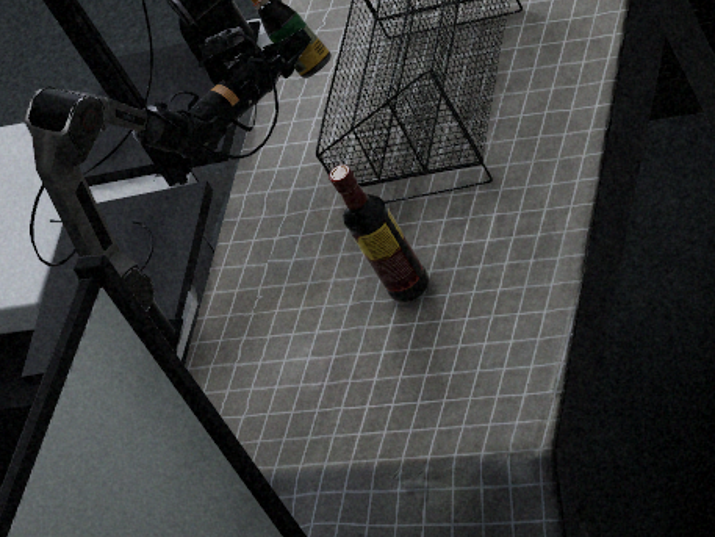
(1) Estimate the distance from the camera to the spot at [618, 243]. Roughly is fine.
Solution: It's about 4.5 m away.
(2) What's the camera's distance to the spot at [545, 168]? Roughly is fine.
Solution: That's 4.5 m.
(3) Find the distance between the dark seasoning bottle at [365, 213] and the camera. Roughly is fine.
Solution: It's 4.3 m away.
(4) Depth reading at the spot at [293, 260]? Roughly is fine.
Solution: 4.6 m.
